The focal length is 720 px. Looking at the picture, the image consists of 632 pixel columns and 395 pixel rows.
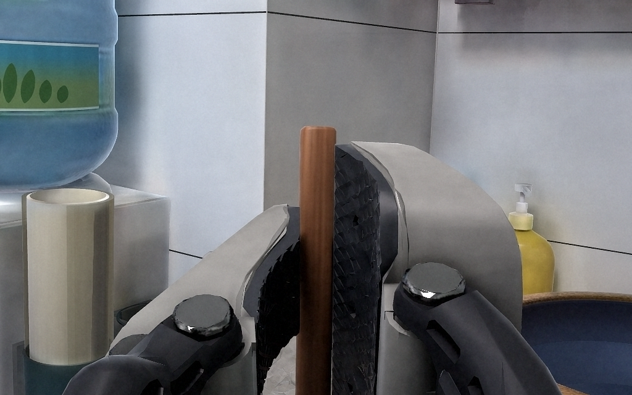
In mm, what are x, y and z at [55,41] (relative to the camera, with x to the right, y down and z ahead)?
(-287, -173, 793)

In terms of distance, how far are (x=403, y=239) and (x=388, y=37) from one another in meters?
0.955

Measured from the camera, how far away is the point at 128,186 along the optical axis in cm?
98.8

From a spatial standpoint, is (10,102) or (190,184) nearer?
(10,102)

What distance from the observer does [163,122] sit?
3.053 feet

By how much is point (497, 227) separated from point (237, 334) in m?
0.038

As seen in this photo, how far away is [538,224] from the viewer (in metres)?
1.080

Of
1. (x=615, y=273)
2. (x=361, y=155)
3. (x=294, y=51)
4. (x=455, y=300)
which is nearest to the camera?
(x=455, y=300)

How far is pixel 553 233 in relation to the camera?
1.068 m

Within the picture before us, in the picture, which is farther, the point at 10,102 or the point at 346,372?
the point at 10,102

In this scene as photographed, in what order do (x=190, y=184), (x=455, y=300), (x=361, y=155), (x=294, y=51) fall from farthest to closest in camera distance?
(x=190, y=184)
(x=294, y=51)
(x=361, y=155)
(x=455, y=300)

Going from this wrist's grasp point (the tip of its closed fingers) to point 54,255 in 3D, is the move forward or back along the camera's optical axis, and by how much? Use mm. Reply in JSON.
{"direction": "forward", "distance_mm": 566}

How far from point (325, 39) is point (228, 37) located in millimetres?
128

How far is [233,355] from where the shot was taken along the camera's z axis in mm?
96

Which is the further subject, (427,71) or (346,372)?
(427,71)

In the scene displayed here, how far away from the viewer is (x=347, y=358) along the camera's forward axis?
132 millimetres

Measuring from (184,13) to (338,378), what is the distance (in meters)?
0.809

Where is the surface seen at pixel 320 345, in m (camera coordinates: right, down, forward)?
(0.001, 0.030, 0.145)

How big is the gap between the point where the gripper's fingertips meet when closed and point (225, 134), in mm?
733

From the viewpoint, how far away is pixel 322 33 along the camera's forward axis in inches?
35.25

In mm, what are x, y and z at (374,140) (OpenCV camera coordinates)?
(84, -82, 1028)

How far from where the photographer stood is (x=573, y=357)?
923 millimetres

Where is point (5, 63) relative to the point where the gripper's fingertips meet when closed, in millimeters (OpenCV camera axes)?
(-332, -149, 619)

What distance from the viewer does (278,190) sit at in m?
0.865

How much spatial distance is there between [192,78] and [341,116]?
0.201 meters

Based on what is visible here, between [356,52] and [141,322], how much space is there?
0.884 meters

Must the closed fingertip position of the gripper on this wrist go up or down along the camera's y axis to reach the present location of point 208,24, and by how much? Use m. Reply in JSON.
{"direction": "up", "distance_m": 0.213}
